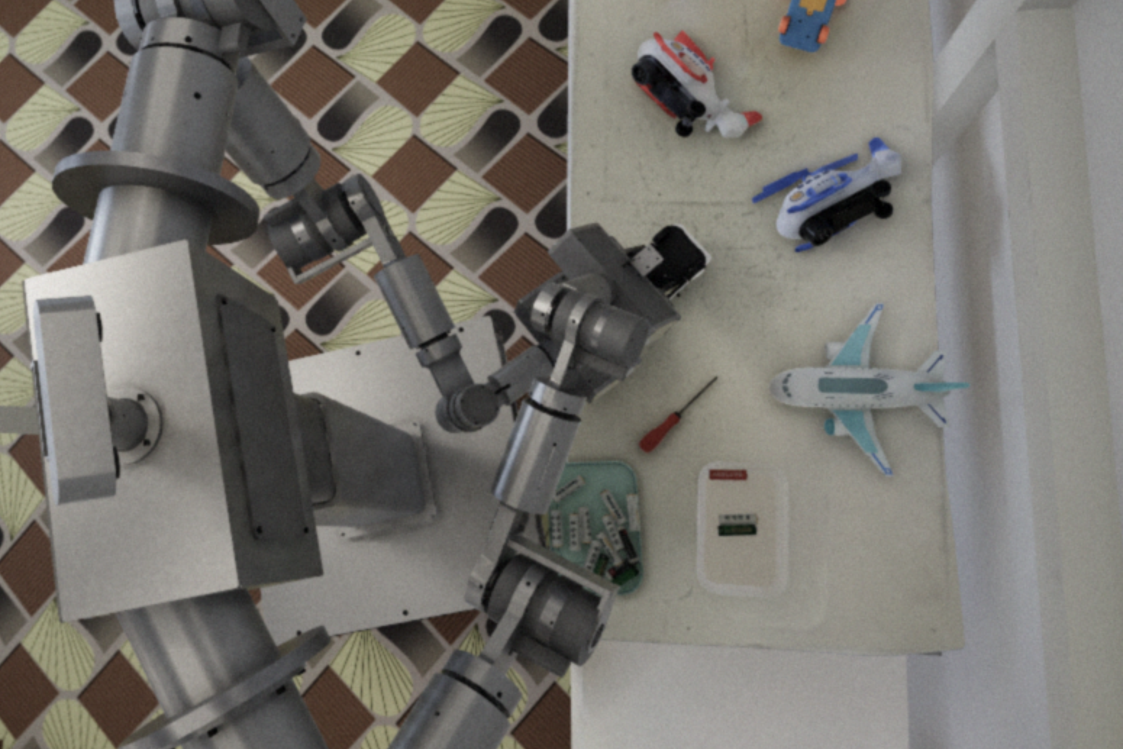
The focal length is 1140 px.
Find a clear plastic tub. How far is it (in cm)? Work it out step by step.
Position in the image: (757, 567)
Endpoints: (743, 462), (743, 596)
Apparent size = 596 - 462 = 134 px
True size ≈ 17.4 cm
Distance from the camera = focal length · true size / apparent size = 1140 · 17.4 / 134 = 148.0 cm
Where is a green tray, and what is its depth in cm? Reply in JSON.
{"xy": [609, 470], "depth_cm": 156.9}
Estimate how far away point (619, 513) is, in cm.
154.3
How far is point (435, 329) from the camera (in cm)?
151.9
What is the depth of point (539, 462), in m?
1.26
